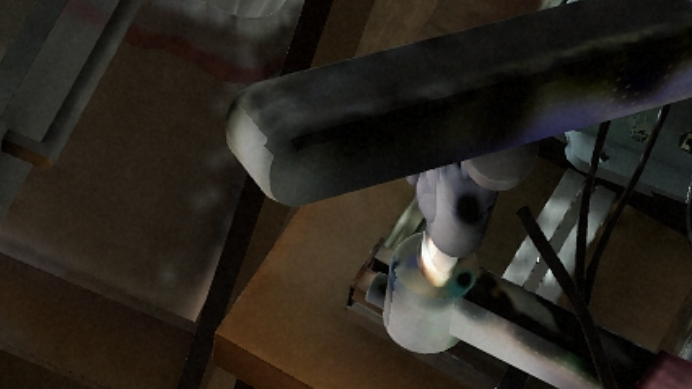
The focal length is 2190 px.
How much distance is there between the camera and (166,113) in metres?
1.708

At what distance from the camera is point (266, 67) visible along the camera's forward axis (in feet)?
5.389

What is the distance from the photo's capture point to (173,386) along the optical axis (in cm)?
201.1

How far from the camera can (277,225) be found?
2119mm

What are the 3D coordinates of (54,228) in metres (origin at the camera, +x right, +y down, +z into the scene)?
(-0.253, 0.030, 1.900)

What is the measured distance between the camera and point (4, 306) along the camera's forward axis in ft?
6.575

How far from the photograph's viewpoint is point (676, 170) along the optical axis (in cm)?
147.5

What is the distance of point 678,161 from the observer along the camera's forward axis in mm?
1472

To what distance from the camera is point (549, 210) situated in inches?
57.71

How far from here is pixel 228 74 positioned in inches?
64.47

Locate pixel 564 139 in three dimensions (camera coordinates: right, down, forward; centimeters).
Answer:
(14.7, -3.7, 147.6)

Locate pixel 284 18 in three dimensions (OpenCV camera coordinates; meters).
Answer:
(-0.045, -0.129, 1.605)
